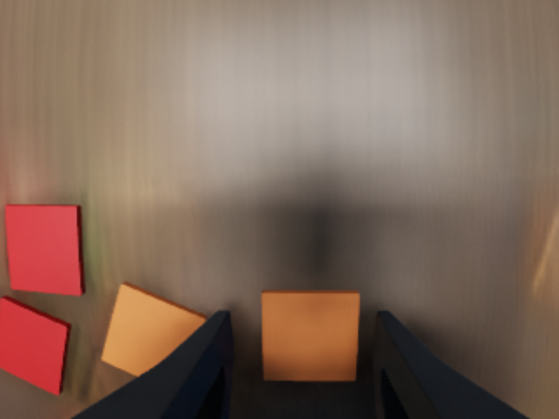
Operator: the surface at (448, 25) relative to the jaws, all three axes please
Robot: In gripper coordinates, the offset from the fingertips to the surface at (448, 25) is 3.8 cm to the right, 7.3 cm up and 3.5 cm forward.
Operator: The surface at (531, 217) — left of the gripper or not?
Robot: No.
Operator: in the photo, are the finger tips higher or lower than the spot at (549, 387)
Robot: The finger tips are higher in the photo.
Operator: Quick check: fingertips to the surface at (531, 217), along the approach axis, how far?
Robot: The remaining forward travel before the fingers are even with the surface at (531, 217) is 1.7 cm.
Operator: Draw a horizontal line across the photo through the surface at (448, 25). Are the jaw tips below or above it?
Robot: In the photo, the jaw tips are below the surface at (448, 25).
